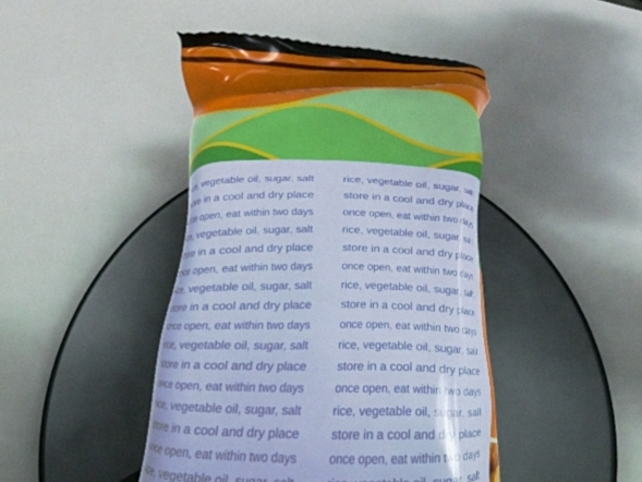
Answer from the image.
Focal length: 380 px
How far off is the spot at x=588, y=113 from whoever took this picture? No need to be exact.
24 centimetres

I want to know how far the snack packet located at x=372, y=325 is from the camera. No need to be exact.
9 centimetres

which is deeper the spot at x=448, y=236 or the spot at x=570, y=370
the spot at x=570, y=370

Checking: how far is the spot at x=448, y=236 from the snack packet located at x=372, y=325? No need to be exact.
3 centimetres

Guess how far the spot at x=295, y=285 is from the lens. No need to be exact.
9 centimetres

